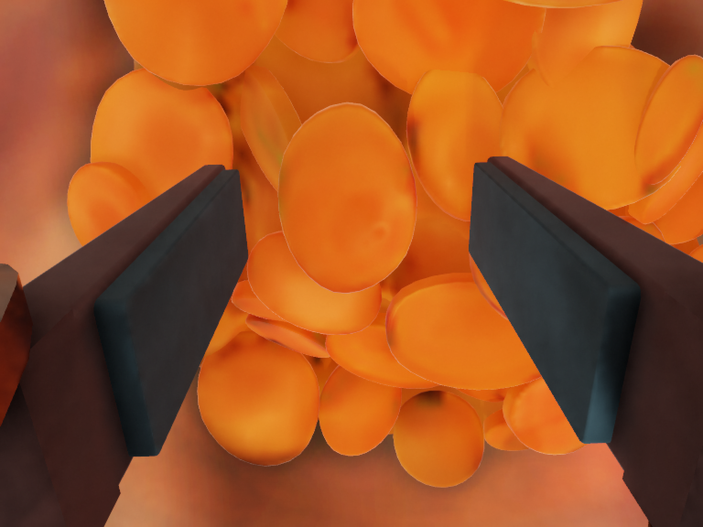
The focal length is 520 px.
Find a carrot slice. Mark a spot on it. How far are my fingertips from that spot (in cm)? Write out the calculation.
Where the fingertips would meet: pixel (357, 209), depth ≈ 11.0 cm
Carrot slice: pixel (341, 251), depth ≈ 12.6 cm
Ahead = object depth - fingertip depth = 12.6 - 11.0 = 1.6 cm
Right of the fingertips ≈ -0.4 cm
Down from the fingertips ≈ 0.8 cm
Straight-line distance = √(ahead² + right² + down²) = √(1.6² + (-0.4)² + 0.8²) = 1.8 cm
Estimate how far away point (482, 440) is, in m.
0.171
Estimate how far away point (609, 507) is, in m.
0.152
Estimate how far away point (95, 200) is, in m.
0.145
